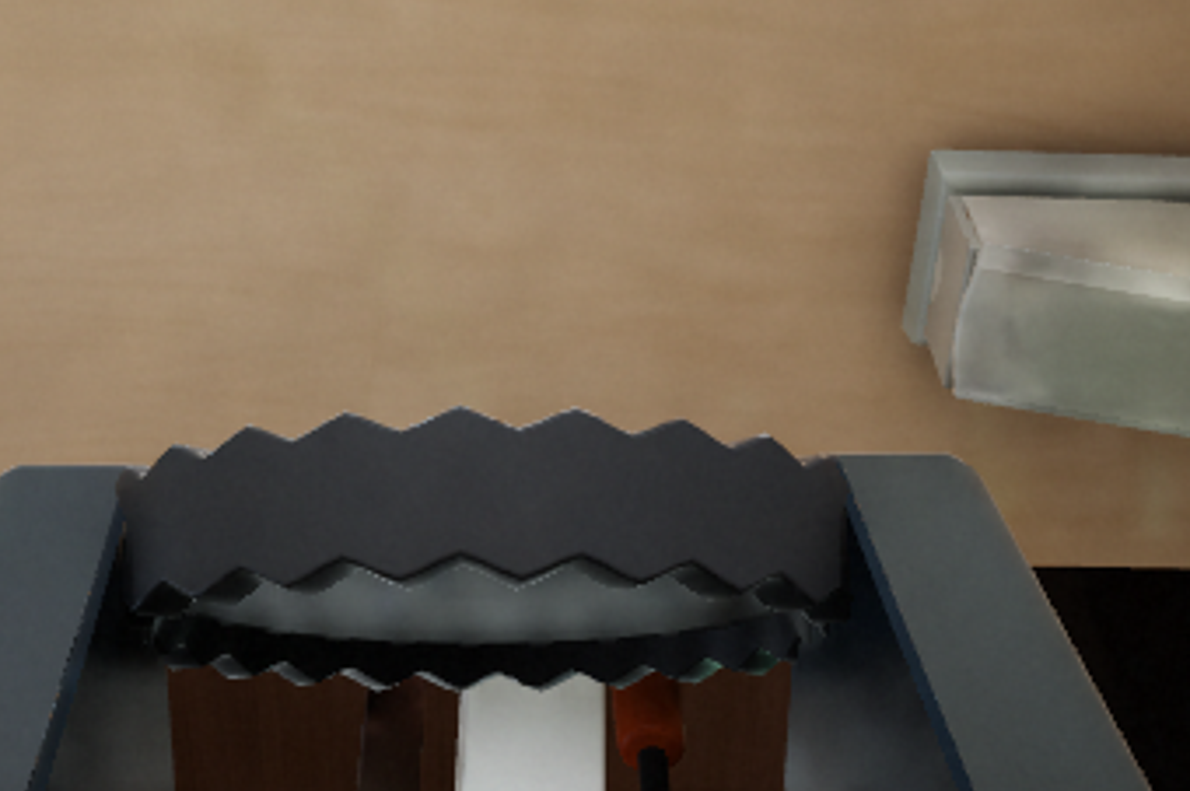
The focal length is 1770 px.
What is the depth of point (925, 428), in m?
0.34
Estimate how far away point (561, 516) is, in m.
0.06
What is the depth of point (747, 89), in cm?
30.4
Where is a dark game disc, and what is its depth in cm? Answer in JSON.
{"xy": [267, 572], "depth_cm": 6.3}
